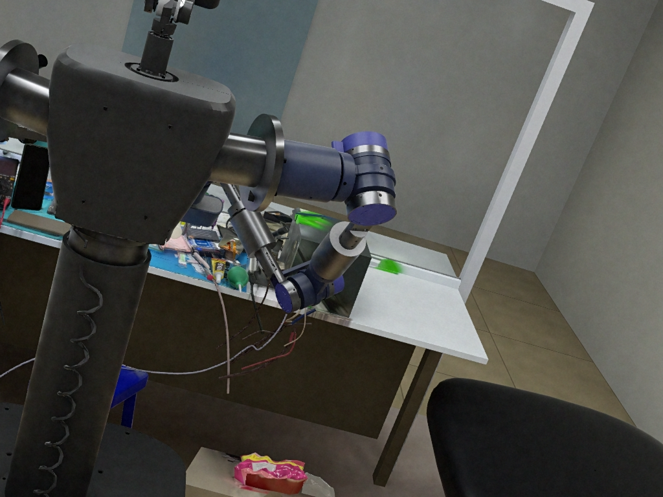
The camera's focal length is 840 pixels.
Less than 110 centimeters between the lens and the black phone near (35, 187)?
No.
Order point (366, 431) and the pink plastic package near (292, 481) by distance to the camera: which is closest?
The pink plastic package near (292, 481).
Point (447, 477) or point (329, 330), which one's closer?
Point (447, 477).
